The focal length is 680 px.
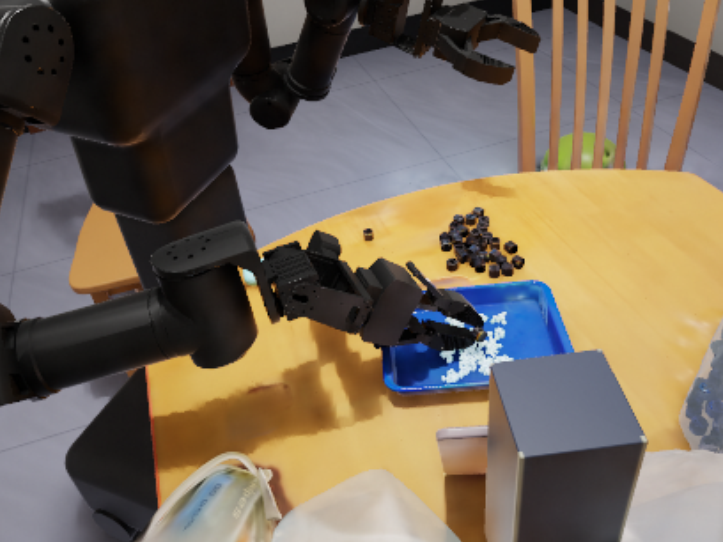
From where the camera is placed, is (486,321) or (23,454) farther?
(23,454)

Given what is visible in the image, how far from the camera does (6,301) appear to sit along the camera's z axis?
2202 millimetres

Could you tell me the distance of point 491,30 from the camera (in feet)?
3.309

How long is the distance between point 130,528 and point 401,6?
3.868ft

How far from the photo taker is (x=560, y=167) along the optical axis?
2.333 meters

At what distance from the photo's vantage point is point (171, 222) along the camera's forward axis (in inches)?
39.34

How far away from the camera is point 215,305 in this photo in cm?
64.9

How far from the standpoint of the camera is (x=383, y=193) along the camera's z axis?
246.2 centimetres

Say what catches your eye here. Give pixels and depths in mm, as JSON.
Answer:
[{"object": "dark box", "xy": [541, 526], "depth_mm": 499}, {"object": "beige bag", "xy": [236, 528], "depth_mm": 632}]

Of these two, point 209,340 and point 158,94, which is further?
point 158,94

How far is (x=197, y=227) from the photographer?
40.78 inches

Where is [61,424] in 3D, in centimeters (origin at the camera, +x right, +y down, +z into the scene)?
(-79.1, 40.3, 178.1)

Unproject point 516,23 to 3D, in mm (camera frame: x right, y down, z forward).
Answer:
(228, -364, 1008)

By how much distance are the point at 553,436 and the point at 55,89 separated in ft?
1.923

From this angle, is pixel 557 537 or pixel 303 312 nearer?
pixel 557 537

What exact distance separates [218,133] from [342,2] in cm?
26.9

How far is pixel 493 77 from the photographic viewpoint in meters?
0.936

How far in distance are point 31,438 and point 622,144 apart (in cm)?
162.6
